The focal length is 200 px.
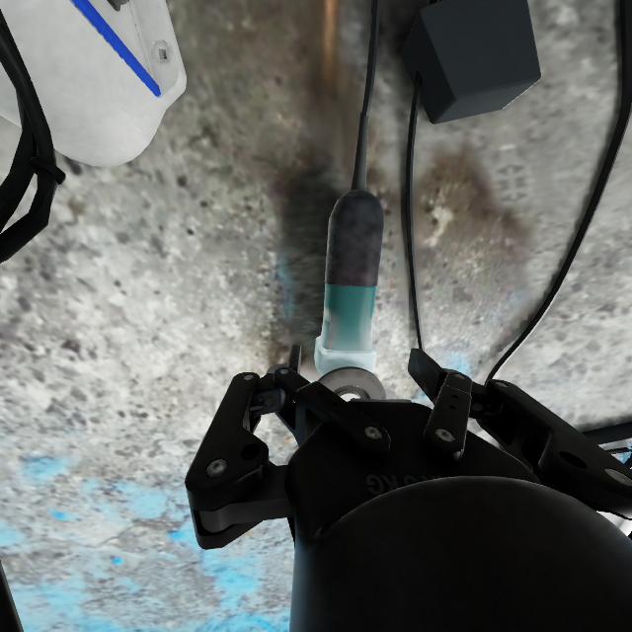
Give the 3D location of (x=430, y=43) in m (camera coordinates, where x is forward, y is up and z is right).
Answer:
(0.152, 0.206, 0.087)

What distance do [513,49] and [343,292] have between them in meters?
0.222

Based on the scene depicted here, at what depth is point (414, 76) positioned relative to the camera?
178 mm

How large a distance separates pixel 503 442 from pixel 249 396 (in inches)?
5.01

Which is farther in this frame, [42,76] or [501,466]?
[42,76]

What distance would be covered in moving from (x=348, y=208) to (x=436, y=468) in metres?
0.177

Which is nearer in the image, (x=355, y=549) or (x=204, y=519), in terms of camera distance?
(x=355, y=549)

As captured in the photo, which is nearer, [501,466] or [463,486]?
[463,486]

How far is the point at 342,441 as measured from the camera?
7.3cm

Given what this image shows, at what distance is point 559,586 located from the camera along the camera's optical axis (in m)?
0.025

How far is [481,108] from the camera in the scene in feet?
0.588

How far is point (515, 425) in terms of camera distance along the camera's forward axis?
102 millimetres

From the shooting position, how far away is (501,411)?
0.105 meters

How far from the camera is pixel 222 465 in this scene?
2.39 inches

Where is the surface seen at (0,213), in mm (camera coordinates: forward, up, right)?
(64, 33, -100)

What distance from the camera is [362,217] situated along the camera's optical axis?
17.2 centimetres

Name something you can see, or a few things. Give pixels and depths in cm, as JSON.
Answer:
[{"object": "black power cord", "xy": [625, 46], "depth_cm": 17.4}, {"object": "black box", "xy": [456, 72], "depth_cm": 15.5}]
